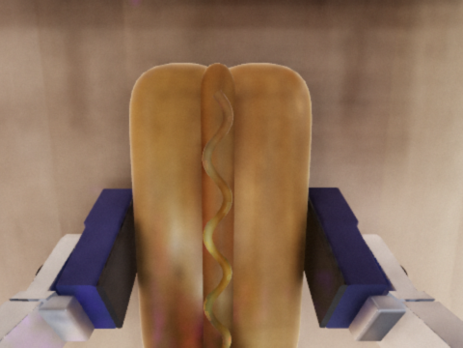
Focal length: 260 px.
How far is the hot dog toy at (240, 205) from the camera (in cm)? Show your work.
True span ~ 4.7 cm
Endpoints: (133, 205), (307, 205)
Span in pixels = 307 - 133 = 174 px
Depth = focal length * true span / span in pixels = 260 * 4.7 / 174 = 7.0 cm
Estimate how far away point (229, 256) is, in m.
0.068
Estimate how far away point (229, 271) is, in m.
0.068
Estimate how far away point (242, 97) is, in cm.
6.3
